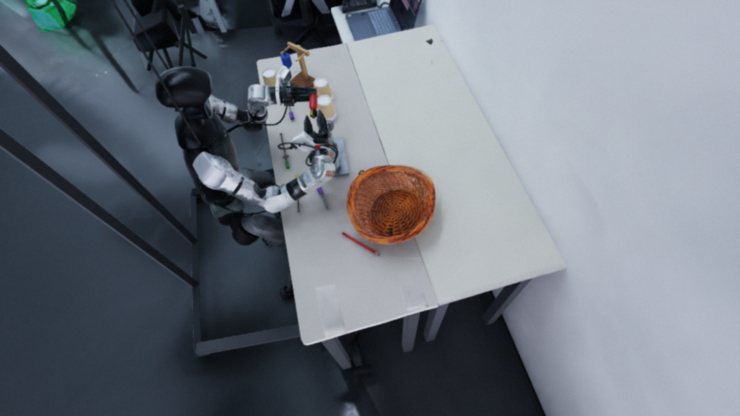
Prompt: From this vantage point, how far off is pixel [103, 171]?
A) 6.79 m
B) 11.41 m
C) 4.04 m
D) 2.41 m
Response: D

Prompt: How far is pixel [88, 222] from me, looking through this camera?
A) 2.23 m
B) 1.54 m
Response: A

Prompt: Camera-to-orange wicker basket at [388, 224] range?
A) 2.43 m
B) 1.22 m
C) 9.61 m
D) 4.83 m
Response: B

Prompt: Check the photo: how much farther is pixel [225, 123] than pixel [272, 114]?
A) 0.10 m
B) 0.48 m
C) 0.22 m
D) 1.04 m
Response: D

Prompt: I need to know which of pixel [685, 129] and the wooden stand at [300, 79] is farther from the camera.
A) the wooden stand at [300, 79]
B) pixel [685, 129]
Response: A

